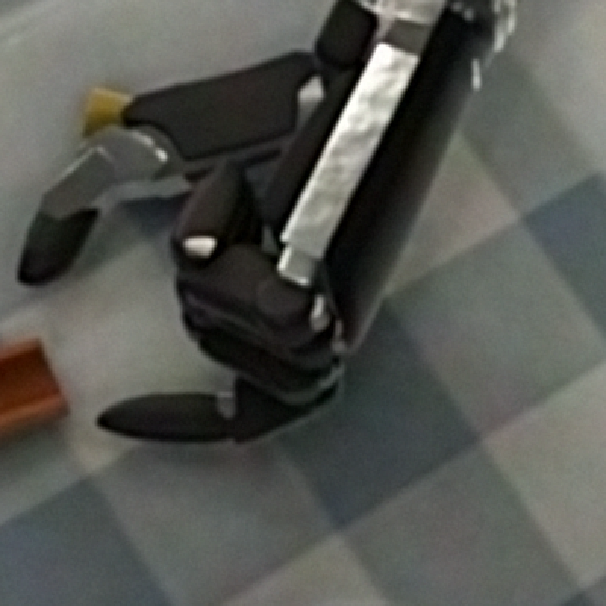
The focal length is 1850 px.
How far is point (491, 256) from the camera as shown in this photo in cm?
59.4

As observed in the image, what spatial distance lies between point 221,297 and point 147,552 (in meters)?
0.098

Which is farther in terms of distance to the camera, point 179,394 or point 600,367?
point 600,367

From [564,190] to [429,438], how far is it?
9.8 cm

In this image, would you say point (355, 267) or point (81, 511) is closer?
point (355, 267)

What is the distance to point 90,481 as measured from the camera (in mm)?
555

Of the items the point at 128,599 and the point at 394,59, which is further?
the point at 128,599

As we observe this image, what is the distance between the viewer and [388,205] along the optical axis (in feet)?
1.615

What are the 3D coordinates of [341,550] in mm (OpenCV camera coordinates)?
(12, 74, 557)

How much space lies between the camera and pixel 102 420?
54.1 centimetres

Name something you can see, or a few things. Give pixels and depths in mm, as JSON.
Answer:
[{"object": "orange open channel", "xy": [26, 396], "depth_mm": 557}]

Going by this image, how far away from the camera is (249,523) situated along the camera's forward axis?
1.826ft

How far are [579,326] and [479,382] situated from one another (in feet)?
0.127

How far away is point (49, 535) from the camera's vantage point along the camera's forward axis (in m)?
0.549

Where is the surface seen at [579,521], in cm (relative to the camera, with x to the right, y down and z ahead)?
(8.5, 6.7, 56.8)

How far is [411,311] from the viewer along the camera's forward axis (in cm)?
58.5

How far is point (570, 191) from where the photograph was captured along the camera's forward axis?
605mm

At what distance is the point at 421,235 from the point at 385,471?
0.079 metres
